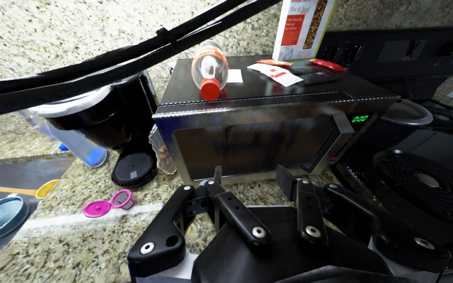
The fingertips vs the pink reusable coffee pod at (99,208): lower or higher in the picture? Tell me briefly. In the picture, the fingertips appear higher than the pink reusable coffee pod at (99,208).
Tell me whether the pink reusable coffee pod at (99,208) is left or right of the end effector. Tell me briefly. It's left for the pink reusable coffee pod.
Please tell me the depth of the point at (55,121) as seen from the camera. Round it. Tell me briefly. Its depth is about 10 in.
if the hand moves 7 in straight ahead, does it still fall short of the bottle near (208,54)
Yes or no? No.
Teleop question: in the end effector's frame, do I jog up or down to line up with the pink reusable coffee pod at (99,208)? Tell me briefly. You'd move down.
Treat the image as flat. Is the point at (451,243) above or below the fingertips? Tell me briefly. In the image, the point at (451,243) is below the fingertips.
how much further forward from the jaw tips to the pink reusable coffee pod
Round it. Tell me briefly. Estimated 6 in.
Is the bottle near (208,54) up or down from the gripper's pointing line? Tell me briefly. Move the gripper up.
